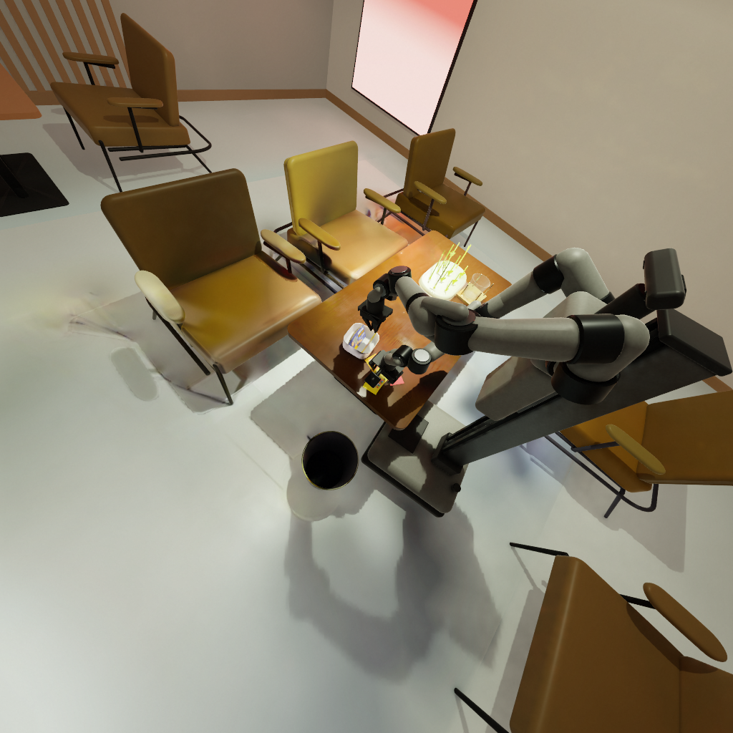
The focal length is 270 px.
Operator: Which one is more in the foreground, the black round trash bin located at (327, 464) or the spot at (416, 202)?
Robot: The closer one is the black round trash bin located at (327, 464).
Operator: Please determine how far apart the chair located at (227, 314) and the black round trash bin located at (327, 464) are. Report lengths in m.
Robot: Close to 0.89 m.
Operator: Report the depth value at the chair located at (227, 314). Report lengths in m.
Robot: It's roughly 1.27 m from the lens.
Operator: What depth does the camera see the spot at (623, 714) at (m)?
Robot: Roughly 0.88 m from the viewpoint.
